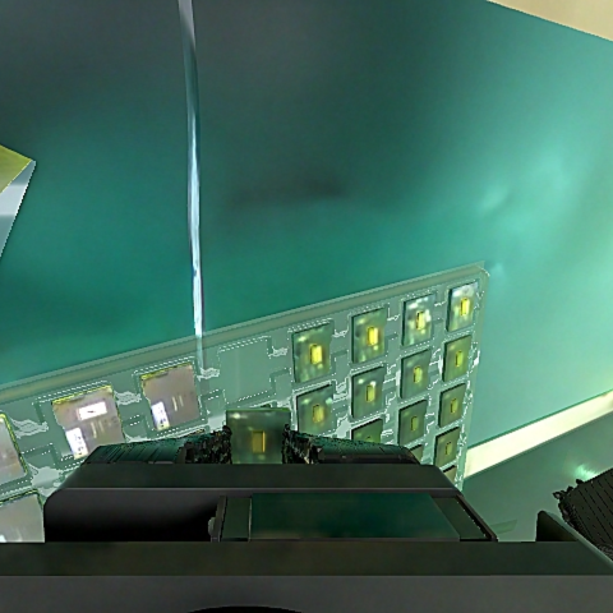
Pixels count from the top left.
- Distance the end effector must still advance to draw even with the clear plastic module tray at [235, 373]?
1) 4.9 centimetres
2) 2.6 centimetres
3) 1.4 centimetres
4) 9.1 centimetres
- 1
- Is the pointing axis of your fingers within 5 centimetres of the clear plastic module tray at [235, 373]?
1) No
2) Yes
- 2
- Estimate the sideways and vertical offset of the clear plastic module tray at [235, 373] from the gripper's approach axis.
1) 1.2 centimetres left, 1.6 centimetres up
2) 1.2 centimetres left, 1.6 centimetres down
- 1
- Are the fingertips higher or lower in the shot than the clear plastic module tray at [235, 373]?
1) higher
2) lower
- 2
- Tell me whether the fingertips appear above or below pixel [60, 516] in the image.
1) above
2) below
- 1
